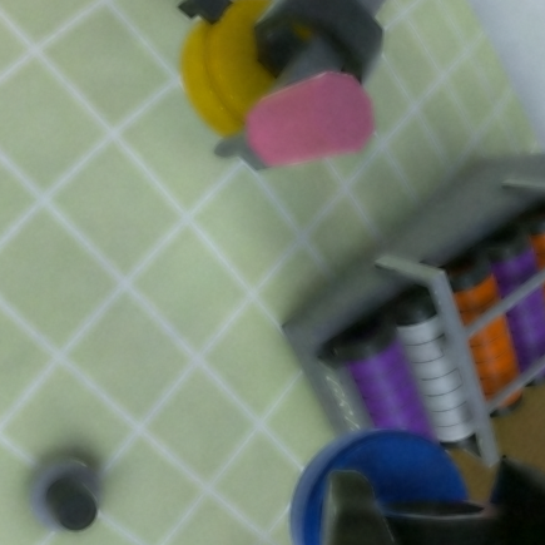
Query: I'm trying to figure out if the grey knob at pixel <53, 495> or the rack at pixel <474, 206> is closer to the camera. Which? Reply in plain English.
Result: The grey knob, by the look of it.
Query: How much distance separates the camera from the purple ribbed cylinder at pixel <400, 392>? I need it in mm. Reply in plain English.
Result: About 247 millimeters from the camera.
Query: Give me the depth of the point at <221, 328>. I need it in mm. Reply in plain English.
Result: 251 millimeters.
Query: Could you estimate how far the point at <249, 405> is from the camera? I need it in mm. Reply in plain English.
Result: Estimated at 260 millimeters.
